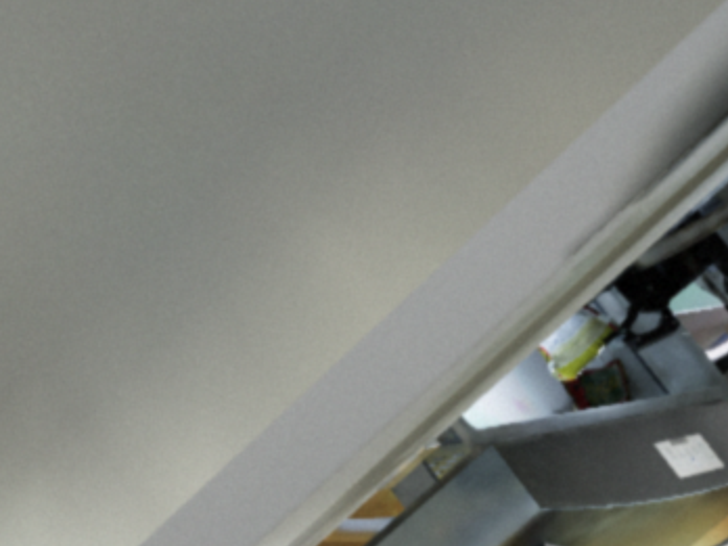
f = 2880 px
By my estimate, the surface at 293,147 is 2.23 metres from the camera.
Between the surface at 697,358 and the surface at 469,498, the one lying at greater depth is the surface at 697,358.
Along the camera's viewing axis, the surface at 469,530 is 2.78 metres out.
The estimated distance from the surface at 561,105 to the surface at 469,530 is 0.75 metres.
The z-distance from the camera to the surface at 243,404 is 2.26 metres.
The distance from the camera to the surface at 561,105 is 2.13 metres.
The distance from the surface at 243,404 to the surface at 469,498 is 0.57 metres.
Looking through the camera, the surface at 208,176 is about 2.26 metres away.
